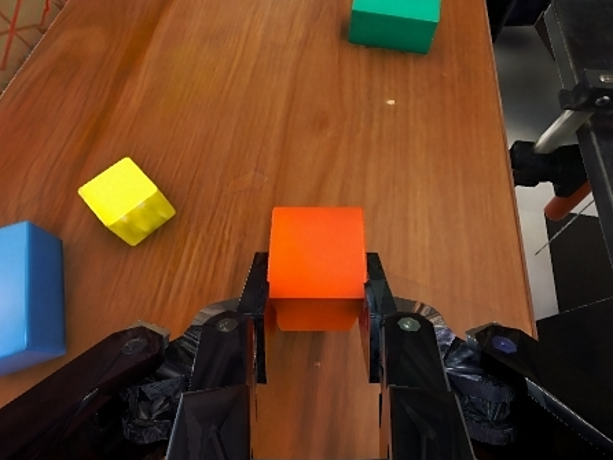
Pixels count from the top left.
> How wide is the orange arch block at column 323, row 295, for grasping purposes? Answer in a sentence.
To fit around the orange arch block at column 323, row 295, the fingers should spread 29 millimeters.
> How far from the camera would you say the orange arch block at column 323, row 295 is? Answer in a sentence.
From the viewpoint of this photo, the orange arch block at column 323, row 295 is 105 millimeters away.
> Say how far the small yellow block at column 125, row 216 is from the orange arch block at column 323, row 295. Answer in a sentence.
Between the small yellow block at column 125, row 216 and the orange arch block at column 323, row 295, the distance is 119 millimeters.
